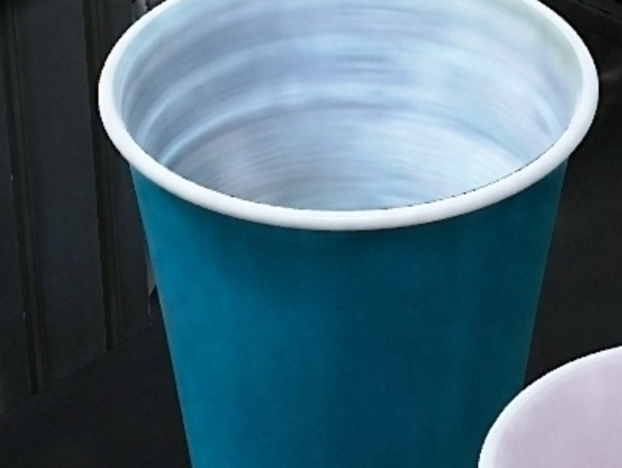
How far is the point at 361,133 from me, looking through this camera?
~23.9 inches.
How far is the point at 360,401 from me, looking through this camera?
~21.7 inches.
How far is the point at 252,71 from me, looking through this camera?
~23.4 inches.
How far is the point at 253,439 from me, looking through this camera?
~22.2 inches.
How far is the point at 289,401 from me, looking through this camera?
~21.8 inches.
How far is the point at 410,274 from me, looking through this camera?
~20.8 inches.
i need the depth for the point at 589,248
~27.9 inches.
